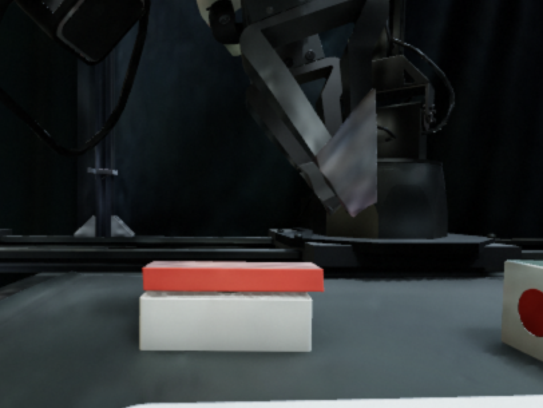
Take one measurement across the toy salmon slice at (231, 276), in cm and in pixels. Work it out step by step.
Actual size ~ 7.4 cm
Endpoints: (143, 276), (323, 276)
Apparent size = 323 - 143 = 180 px
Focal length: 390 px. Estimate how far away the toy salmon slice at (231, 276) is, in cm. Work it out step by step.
Distance = focal length * actual size / apparent size = 390 * 7.4 / 180 = 16.0 cm
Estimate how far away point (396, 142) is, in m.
0.39
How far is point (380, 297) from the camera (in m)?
0.26
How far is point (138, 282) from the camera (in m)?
0.30
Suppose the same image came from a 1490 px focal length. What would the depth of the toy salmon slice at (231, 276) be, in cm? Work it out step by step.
Distance = focal length * actual size / apparent size = 1490 * 7.4 / 180 = 61.3 cm
